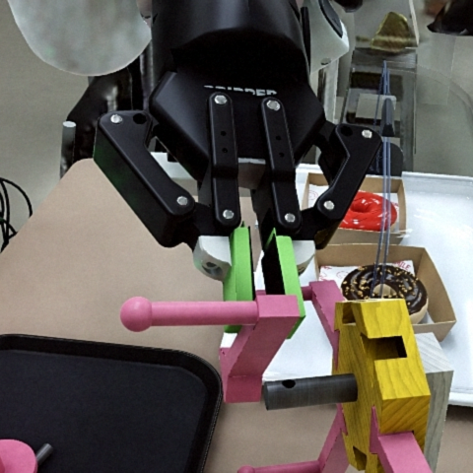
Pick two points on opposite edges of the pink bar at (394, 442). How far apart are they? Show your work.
True size ≈ 2.0 cm
Edges: (374, 453), (412, 434)
Size in pixels = √((412 - 374)² + (453 - 434)²) = 42 px
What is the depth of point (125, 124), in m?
0.341
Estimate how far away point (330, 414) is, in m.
0.726
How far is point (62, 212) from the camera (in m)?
1.034
